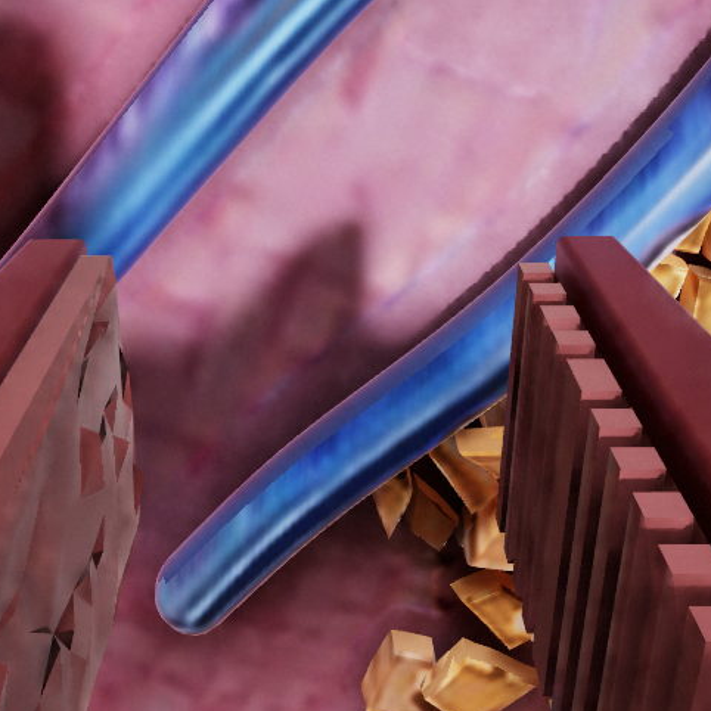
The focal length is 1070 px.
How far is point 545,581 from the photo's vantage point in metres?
0.06

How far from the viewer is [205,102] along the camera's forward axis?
4.36 inches

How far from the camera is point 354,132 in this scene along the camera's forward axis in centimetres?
12.7

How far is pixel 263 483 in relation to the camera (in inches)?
5.14

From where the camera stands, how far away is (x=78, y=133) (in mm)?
124

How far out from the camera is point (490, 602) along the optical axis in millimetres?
144

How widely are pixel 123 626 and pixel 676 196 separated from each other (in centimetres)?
9.1

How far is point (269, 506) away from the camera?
0.13m

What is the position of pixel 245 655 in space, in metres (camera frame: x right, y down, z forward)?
(-0.016, 0.043, 0.150)

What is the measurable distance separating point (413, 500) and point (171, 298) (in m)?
0.04

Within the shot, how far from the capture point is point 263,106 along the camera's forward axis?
0.373 ft

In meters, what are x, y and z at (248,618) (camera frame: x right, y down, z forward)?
(-0.015, 0.037, 0.148)

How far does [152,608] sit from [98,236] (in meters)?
0.06

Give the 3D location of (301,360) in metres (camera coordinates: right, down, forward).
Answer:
(-0.007, 0.001, 0.136)

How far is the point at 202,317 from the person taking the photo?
0.13 meters
